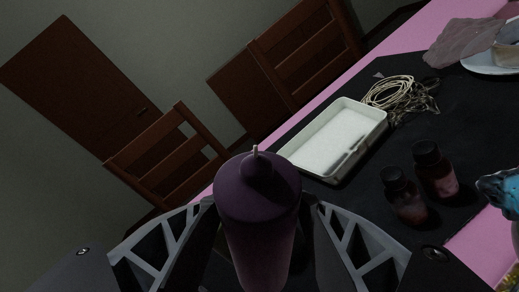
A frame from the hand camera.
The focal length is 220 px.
whats the distance gripper tips -> the brown bottle at column 446, row 185
=> That's about 0.192 m.
vertical offset, wrist-cam image, gripper line to the translucent rippled sheet at column 483, row 35
=> Offset is 0.127 m up.
Lateral shift needed to align the end effector with the translucent rippled sheet at column 483, row 35?
=> Close to 0.300 m to the right.
Estimate how much forward motion is left before the fingertips draw even with the translucent rippled sheet at column 483, row 35.
=> Estimated 0.231 m.
